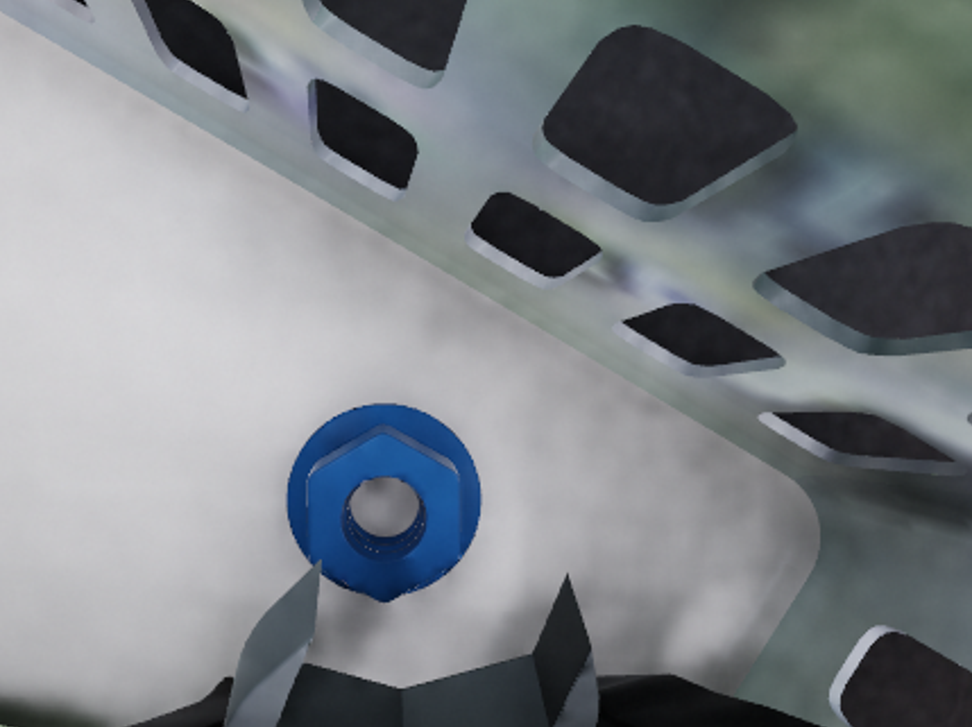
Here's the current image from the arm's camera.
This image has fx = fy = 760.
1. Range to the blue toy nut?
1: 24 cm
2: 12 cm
2
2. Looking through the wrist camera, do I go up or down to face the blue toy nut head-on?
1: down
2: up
2
